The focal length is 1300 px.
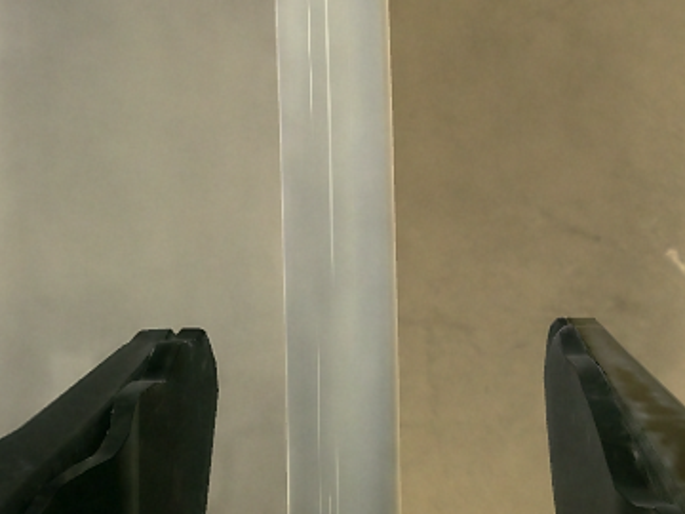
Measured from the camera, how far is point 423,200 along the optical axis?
0.333 meters

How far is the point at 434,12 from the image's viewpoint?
331mm

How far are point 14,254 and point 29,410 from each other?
0.130 ft

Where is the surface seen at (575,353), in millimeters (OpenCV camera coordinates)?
(24, 10, 131)

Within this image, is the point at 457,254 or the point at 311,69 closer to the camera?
the point at 311,69

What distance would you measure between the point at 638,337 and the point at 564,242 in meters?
0.031

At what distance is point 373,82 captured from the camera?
0.503 ft

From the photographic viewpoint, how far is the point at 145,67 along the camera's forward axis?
0.331m

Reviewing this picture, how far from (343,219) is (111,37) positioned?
19.6cm

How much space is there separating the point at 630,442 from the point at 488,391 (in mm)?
228

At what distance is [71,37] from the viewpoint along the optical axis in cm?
33.2

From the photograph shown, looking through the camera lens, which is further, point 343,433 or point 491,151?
point 491,151

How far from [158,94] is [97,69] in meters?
0.016

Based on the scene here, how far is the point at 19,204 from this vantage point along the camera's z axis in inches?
13.16

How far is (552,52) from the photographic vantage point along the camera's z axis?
330mm

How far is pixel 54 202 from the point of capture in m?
0.334

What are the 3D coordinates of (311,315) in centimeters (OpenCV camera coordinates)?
(-0.4, 0.7, 15.2)

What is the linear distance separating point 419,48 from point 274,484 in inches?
4.60

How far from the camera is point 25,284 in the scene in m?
0.335

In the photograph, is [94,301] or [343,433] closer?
[343,433]

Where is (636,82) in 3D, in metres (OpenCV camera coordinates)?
(0.075, -0.045, 0.329)
